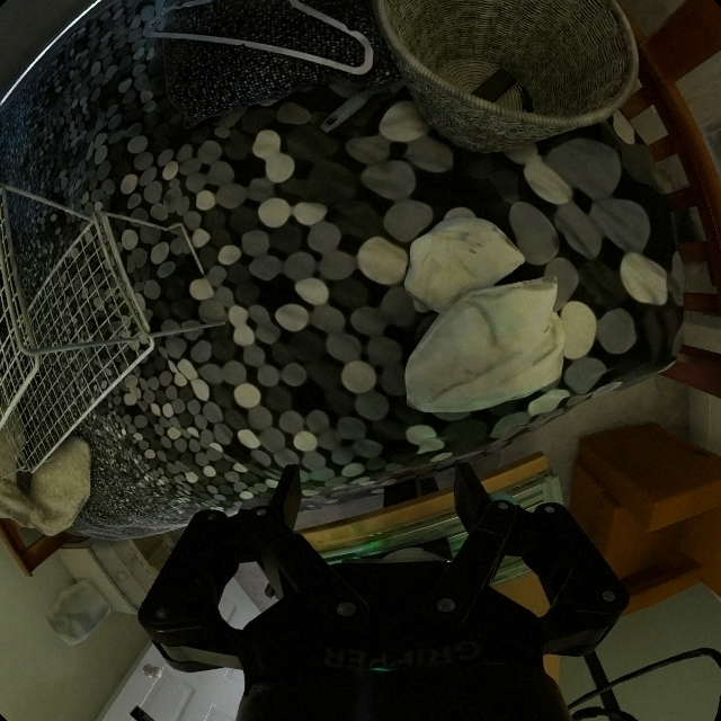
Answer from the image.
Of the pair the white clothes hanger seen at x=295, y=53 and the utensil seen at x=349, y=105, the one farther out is the utensil.
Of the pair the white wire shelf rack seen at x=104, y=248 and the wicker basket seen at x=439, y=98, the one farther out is the white wire shelf rack.
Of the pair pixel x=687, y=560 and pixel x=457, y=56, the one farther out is pixel x=687, y=560.
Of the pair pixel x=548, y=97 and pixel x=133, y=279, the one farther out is pixel x=133, y=279.
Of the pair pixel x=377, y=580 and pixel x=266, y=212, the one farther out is pixel x=266, y=212.
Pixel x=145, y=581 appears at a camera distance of 1.066 meters.
